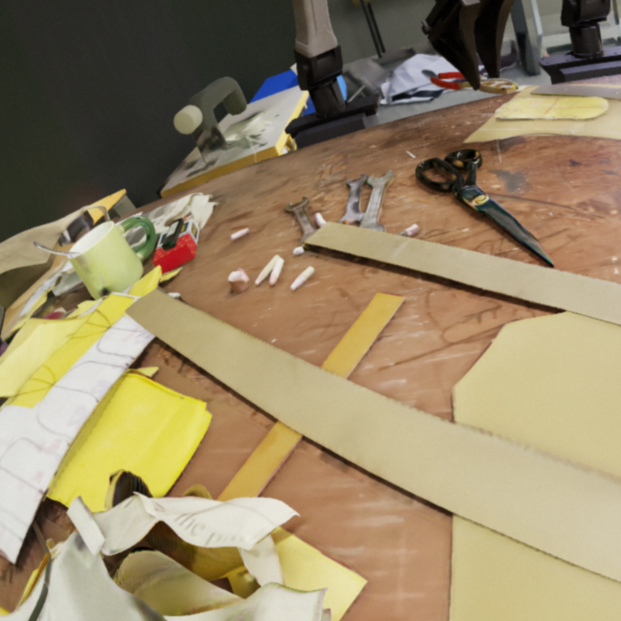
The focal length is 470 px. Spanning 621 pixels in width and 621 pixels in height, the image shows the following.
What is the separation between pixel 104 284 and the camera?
2.081 feet

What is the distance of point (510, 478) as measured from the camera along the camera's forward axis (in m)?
0.227

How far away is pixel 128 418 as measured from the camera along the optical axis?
1.369ft

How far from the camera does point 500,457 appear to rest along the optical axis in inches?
9.43

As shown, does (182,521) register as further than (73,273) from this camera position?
No

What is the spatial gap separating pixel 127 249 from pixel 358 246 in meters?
0.374

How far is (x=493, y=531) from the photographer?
0.696 feet

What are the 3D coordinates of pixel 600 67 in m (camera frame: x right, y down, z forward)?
(0.492, -0.436, 0.634)

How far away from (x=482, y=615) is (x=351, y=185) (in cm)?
51.2

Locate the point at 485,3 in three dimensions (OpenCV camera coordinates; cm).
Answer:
(17.5, -33.8, 40.9)

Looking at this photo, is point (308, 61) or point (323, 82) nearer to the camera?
point (308, 61)

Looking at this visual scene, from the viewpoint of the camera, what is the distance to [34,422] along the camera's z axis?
1.405 ft

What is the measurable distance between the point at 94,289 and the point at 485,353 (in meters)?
0.554

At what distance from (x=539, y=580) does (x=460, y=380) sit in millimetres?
143

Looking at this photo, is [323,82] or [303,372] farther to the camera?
[323,82]

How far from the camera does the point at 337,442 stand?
30.0cm

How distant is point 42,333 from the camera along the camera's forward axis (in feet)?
1.852

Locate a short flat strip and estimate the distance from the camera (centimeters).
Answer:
[531, 277], 33.0 centimeters
